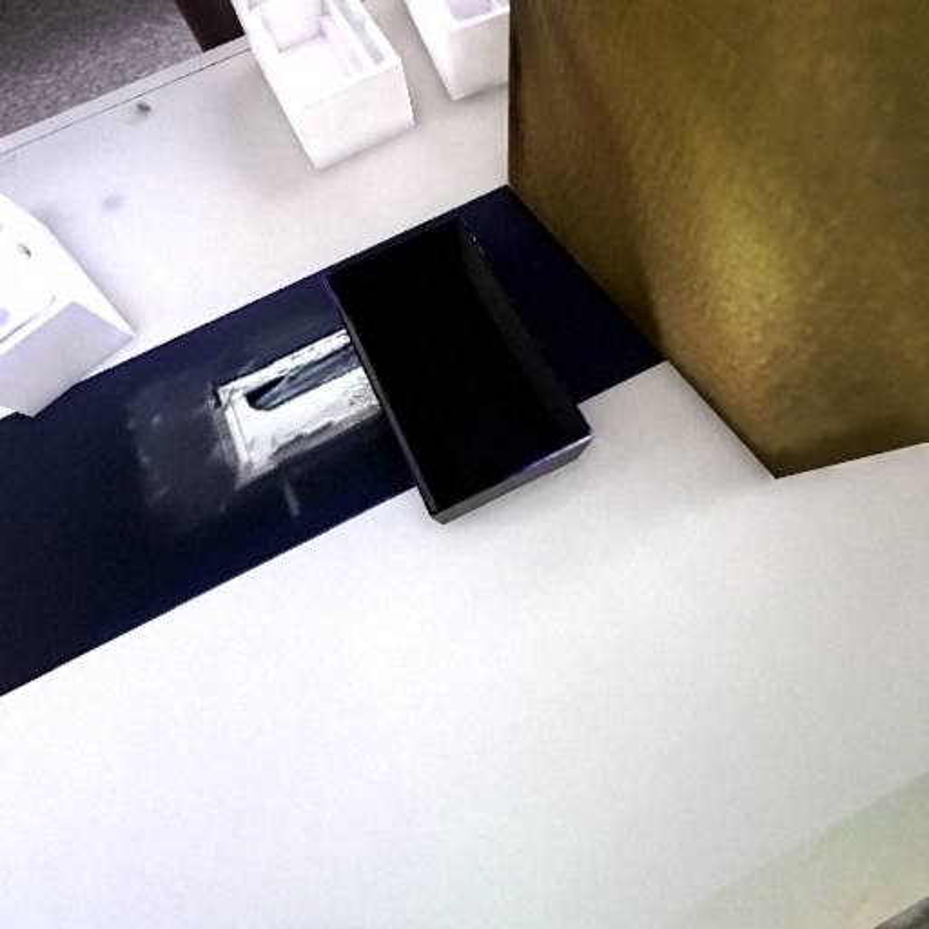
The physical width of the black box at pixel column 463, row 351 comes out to 106 millimeters.
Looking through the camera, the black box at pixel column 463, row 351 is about 280 millimeters away.
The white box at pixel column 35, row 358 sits 272 millimeters from the camera.
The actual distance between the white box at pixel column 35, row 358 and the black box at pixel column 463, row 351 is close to 308 millimeters.
